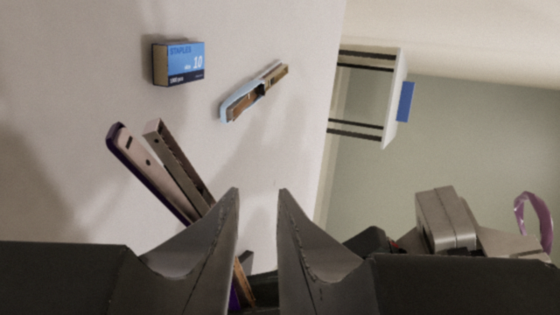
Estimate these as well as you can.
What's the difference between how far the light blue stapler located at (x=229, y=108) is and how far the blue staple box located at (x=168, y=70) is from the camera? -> 0.106 m farther.
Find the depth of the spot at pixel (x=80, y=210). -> 0.249 m or so.
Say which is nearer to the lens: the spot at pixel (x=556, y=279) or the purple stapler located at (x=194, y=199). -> Should be the spot at pixel (x=556, y=279).
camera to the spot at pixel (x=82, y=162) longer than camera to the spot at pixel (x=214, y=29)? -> No
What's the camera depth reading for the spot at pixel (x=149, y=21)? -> That's 0.277 m.
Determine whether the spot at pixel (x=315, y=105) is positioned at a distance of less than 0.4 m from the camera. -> No
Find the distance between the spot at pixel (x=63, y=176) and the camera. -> It's roughly 0.232 m from the lens.
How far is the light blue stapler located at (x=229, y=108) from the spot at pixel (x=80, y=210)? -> About 0.177 m, straight-line.
